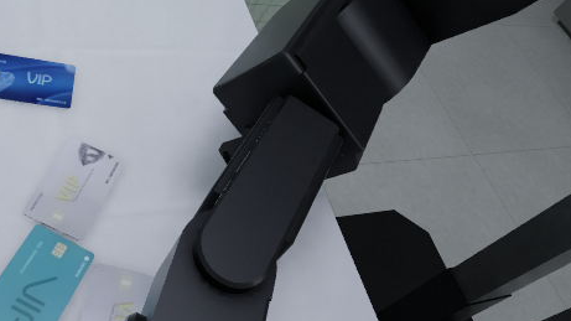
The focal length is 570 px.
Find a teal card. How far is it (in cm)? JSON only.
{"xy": [15, 315], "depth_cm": 41.3}
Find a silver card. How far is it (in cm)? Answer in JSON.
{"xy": [78, 175], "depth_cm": 50.0}
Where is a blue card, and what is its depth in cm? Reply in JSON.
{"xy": [58, 91], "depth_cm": 55.1}
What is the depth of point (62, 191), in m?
0.486
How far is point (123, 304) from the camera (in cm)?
44.2
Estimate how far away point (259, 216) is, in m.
0.320
